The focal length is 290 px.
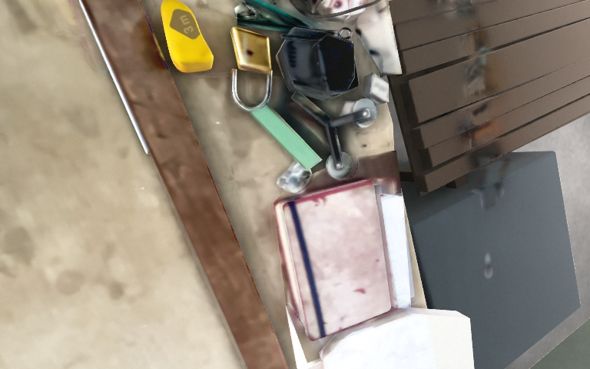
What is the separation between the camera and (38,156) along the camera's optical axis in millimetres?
312

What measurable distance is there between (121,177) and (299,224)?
223 mm

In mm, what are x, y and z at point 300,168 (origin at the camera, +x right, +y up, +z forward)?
(8, 22, 405)

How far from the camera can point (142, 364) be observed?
0.361m

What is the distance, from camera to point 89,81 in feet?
1.058

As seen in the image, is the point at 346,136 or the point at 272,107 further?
the point at 346,136

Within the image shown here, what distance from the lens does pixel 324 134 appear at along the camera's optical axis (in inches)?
16.65

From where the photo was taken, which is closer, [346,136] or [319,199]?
[319,199]

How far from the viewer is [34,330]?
321 millimetres

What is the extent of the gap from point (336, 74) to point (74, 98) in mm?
300

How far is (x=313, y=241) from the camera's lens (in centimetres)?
40.5

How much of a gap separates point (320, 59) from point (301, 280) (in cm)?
29.2

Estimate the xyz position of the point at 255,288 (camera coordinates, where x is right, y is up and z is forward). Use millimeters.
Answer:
(-52, -138, 388)

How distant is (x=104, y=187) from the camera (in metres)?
0.335

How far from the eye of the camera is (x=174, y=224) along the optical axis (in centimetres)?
36.3

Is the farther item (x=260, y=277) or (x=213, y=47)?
(x=260, y=277)

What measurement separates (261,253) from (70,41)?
1.073 feet

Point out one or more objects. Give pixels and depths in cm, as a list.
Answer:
- pink notebook (340,247): 41.6 cm
- green handled pliers (255,11): 37.3 cm
- yellow tape measure (185,40): 31.9 cm
- long brown bar (149,84): 32.9 cm
- brass padlock (259,49): 36.3 cm
- black chunky block (328,61): 36.6 cm
